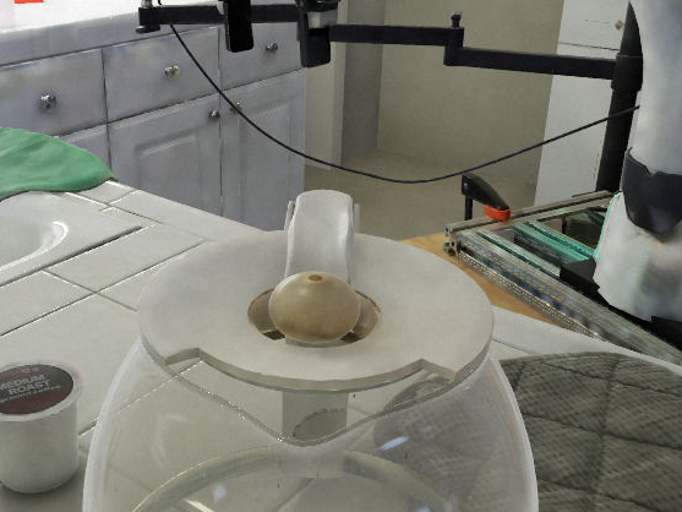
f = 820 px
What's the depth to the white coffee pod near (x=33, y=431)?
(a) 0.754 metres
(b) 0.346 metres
(b)
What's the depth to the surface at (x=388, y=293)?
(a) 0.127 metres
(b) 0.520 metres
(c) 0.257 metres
(c)
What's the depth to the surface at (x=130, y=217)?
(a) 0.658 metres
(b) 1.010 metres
(a)
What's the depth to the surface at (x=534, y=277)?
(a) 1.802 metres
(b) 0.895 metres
(b)
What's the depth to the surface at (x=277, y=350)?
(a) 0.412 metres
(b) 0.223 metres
(b)
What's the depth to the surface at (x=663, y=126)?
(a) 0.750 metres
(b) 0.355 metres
(a)
